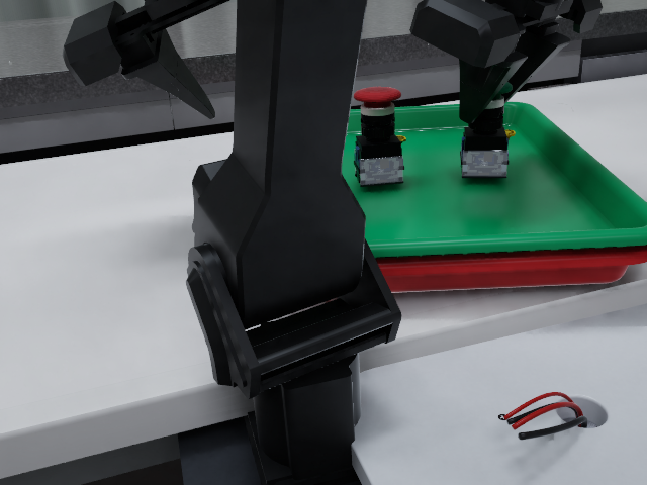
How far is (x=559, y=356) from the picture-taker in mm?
393

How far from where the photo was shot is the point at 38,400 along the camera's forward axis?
362mm

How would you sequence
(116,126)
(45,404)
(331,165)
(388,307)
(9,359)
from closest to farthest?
(331,165) < (388,307) < (45,404) < (9,359) < (116,126)

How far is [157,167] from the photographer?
0.722m

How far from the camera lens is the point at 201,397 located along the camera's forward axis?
370 mm

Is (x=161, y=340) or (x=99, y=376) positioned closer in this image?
(x=99, y=376)

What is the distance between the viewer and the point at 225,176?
305 mm

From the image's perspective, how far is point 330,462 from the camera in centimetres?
33.8

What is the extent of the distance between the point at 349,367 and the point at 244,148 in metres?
0.119

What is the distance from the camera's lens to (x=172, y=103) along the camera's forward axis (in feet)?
2.716

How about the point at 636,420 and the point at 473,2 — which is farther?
the point at 473,2

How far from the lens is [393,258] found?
413 millimetres

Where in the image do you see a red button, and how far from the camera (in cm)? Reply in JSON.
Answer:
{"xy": [373, 165], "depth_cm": 54.2}

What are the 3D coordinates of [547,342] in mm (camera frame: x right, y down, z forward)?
(136, 60, 407)

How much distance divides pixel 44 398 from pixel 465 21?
13.13 inches

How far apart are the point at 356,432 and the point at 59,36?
90.5 centimetres

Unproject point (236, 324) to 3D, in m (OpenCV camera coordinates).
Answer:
(-0.039, 0.037, 0.301)

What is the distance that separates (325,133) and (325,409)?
0.134 meters
